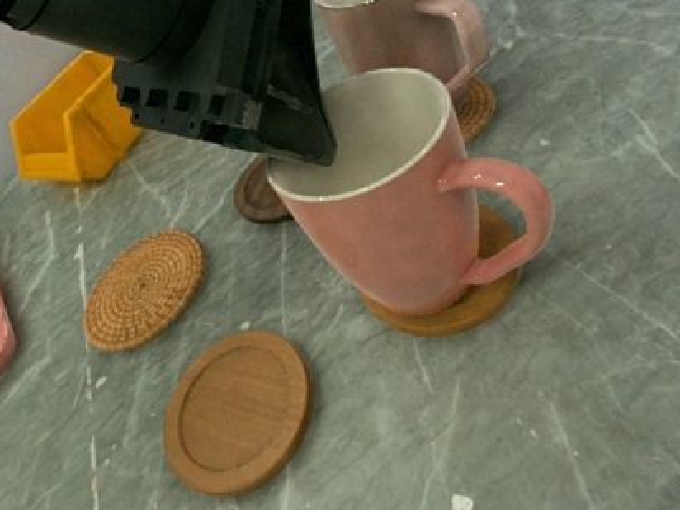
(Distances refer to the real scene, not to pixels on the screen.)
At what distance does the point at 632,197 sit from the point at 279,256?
21.3cm

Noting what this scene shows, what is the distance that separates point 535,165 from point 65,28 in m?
0.272

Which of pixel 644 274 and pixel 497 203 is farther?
pixel 497 203

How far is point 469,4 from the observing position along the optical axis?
0.261 meters

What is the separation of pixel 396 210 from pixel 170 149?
15.28 inches

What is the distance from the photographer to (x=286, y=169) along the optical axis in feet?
0.768

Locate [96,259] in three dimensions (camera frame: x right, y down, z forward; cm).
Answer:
(-22.0, 0.4, 43.6)

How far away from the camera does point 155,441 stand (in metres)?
0.297

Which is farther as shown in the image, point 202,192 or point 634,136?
point 202,192

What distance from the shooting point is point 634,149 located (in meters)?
0.301

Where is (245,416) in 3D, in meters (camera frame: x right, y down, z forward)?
(-0.053, 0.086, 0.278)

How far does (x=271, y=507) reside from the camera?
0.252 metres

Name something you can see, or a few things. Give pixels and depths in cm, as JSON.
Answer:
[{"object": "brown wooden coaster", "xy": [218, 451], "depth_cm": 27.1}, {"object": "woven tan coaster", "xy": [159, 266], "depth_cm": 38.6}, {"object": "pink cup", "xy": [373, 230], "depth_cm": 20.0}]

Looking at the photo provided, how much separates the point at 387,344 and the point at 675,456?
0.126 metres

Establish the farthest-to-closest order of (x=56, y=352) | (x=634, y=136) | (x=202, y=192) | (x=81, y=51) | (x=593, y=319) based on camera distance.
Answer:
1. (x=81, y=51)
2. (x=202, y=192)
3. (x=56, y=352)
4. (x=634, y=136)
5. (x=593, y=319)

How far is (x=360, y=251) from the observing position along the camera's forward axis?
21.2 cm

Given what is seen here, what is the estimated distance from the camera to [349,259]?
0.221m

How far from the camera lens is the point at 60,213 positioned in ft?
1.695
